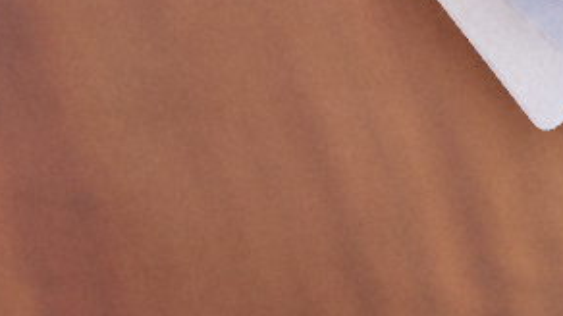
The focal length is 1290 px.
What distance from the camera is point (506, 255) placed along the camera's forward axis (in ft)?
0.354

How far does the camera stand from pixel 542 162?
10.6 centimetres

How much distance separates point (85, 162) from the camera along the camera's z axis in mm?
108

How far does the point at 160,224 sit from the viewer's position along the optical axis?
10.9 cm

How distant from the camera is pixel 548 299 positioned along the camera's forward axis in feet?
0.356

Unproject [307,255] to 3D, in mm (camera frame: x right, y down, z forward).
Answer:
(2, 8, 109)

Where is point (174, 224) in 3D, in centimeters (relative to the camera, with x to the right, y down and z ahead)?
(-0.9, 0.6, 10.9)

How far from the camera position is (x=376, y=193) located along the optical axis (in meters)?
0.107

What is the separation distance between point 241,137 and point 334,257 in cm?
1.3

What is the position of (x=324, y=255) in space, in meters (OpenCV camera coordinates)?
(0.004, 0.008, 0.109)

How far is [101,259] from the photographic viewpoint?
0.110 metres

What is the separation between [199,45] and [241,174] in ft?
0.037

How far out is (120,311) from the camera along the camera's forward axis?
11.1cm

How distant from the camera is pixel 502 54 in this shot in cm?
9.0
